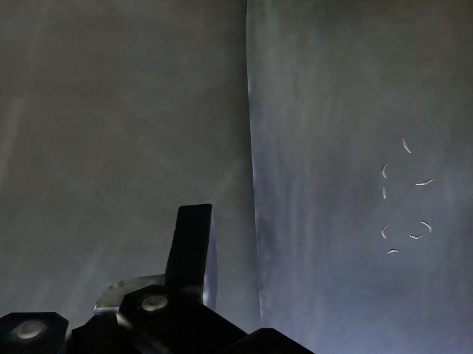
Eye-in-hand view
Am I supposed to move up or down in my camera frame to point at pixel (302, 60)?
up
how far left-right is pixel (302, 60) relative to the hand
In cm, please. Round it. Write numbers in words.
two centimetres left
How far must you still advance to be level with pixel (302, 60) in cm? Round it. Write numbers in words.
one centimetre
